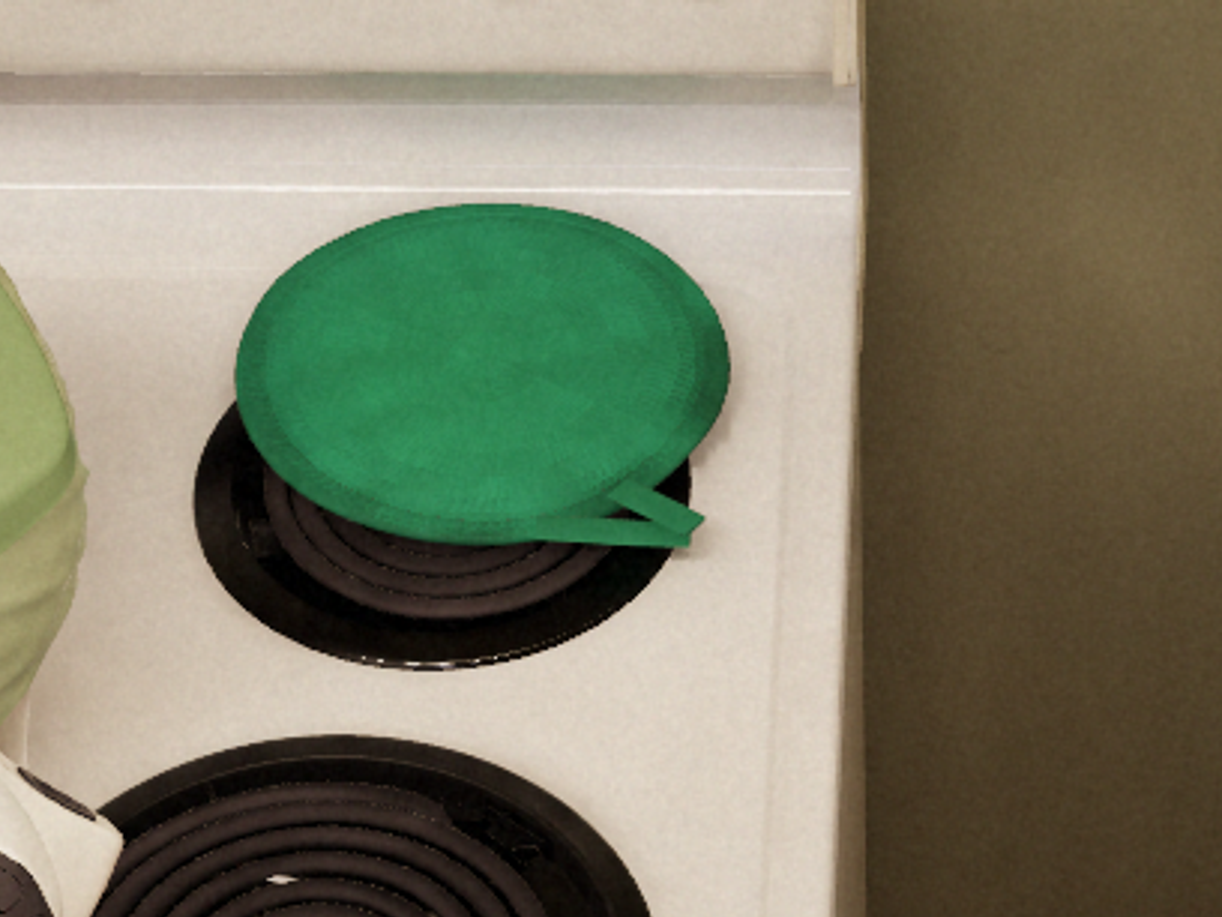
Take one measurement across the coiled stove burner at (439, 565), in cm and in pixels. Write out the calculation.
True size ~ 12.7 cm
Endpoints: (253, 521), (565, 595)
Size in the image = sqrt((565 - 253)**2 + (595 - 521)**2) = 321 px
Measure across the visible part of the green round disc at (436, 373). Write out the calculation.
True size ~ 19.4 cm
Endpoints: (234, 371), (730, 377)
Size in the image = sqrt((730 - 234)**2 + (377 - 371)**2) = 496 px
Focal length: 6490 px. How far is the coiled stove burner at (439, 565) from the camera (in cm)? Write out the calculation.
Distance from the camera = focal length * true size / size in the image = 6490 * 12.7 / 321 = 256.8 cm
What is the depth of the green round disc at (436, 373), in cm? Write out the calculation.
Distance from the camera = focal length * true size / size in the image = 6490 * 19.4 / 496 = 253.8 cm
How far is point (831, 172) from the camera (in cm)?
260.5
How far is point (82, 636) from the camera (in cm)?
248.1
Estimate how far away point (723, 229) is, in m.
2.606
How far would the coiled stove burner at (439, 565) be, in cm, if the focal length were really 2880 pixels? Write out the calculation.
Distance from the camera = focal length * true size / size in the image = 2880 * 12.7 / 321 = 113.9 cm
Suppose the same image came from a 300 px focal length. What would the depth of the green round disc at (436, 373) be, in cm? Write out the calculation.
Distance from the camera = focal length * true size / size in the image = 300 * 19.4 / 496 = 11.7 cm
